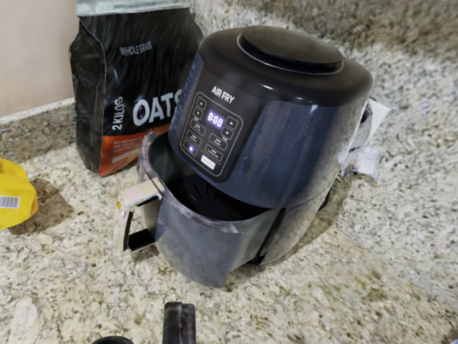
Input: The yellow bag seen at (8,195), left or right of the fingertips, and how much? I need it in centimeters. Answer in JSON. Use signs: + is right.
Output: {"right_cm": -25.9}
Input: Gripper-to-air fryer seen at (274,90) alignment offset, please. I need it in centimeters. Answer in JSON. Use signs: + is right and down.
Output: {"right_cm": 10.1, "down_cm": -4.4}
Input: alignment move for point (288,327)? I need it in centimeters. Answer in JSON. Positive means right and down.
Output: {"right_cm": 15.9, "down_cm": 30.5}
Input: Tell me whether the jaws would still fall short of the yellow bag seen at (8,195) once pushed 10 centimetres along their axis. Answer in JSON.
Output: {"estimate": true}
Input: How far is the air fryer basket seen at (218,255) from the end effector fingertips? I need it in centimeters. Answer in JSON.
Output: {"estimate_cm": 28.6}
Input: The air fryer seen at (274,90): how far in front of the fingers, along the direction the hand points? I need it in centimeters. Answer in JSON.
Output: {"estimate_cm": 25.7}
